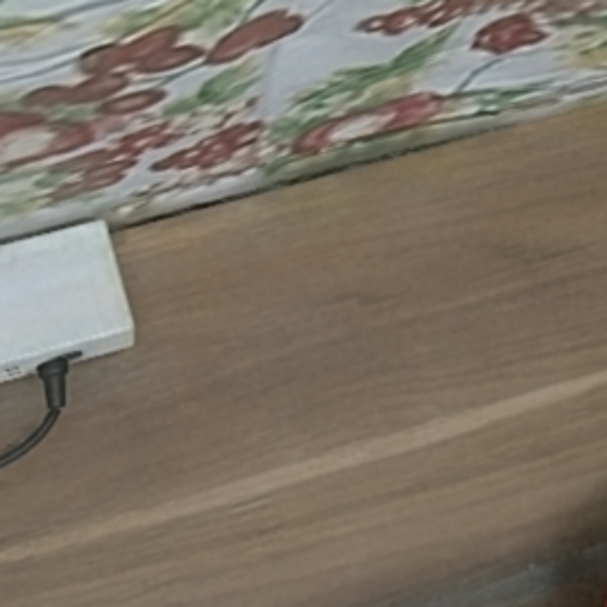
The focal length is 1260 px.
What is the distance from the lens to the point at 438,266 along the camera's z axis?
817 millimetres

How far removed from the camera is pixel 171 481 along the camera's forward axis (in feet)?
2.49

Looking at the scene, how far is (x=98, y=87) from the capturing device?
56.7cm

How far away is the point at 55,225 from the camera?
0.76 meters

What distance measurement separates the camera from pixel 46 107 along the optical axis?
57.5 cm

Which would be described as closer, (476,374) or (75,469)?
(75,469)

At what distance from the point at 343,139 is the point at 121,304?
180 millimetres

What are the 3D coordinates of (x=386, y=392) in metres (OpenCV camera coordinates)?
(0.050, 0.053, 0.792)

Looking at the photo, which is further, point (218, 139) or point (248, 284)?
point (248, 284)

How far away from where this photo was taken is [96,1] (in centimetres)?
48.2

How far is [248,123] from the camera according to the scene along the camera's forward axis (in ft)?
2.32

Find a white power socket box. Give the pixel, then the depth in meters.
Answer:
[46, 281], 0.730 meters

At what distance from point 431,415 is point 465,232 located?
0.12 meters

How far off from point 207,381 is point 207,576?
0.11 metres

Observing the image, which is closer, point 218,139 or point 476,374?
point 218,139

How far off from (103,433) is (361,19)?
30.1 cm

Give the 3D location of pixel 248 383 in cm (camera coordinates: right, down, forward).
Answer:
(-3.4, 4.8, 78.1)

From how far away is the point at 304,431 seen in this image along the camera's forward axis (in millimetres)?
779
